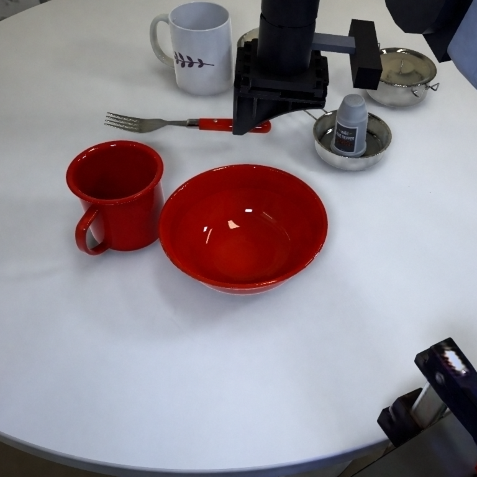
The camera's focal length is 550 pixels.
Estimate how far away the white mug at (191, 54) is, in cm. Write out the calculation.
Actual size ~ 12.3 cm
Opposite edges: (188, 1), (194, 95)
Size in pixels = sqrt((194 - 188)**2 + (95 - 1)**2) = 94 px
Depth = focal length * actual size / size in pixels = 550 * 12.3 / 94 = 72.0 cm
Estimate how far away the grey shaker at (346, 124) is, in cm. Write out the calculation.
Actual size ~ 4.0 cm
Opposite edges: (335, 122), (367, 128)
Size in pixels = sqrt((367 - 335)**2 + (128 - 122)**2) = 33 px
Depth = focal length * actual size / size in pixels = 550 * 4.0 / 33 = 66.7 cm
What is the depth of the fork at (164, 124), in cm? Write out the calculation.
Actual size ~ 14.6 cm
Opposite edges: (108, 122), (232, 128)
Size in pixels = sqrt((232 - 108)**2 + (128 - 122)**2) = 124 px
Depth = focal length * actual size / size in pixels = 550 * 14.6 / 124 = 64.8 cm
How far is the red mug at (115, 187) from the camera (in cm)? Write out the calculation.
Actual size ~ 11.4 cm
Opposite edges: (110, 140), (124, 251)
Size in pixels = sqrt((124 - 110)**2 + (251 - 140)**2) = 112 px
Depth = focal length * actual size / size in pixels = 550 * 11.4 / 112 = 56.0 cm
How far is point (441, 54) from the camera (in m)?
0.285
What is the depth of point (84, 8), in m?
0.907
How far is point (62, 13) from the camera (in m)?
0.891
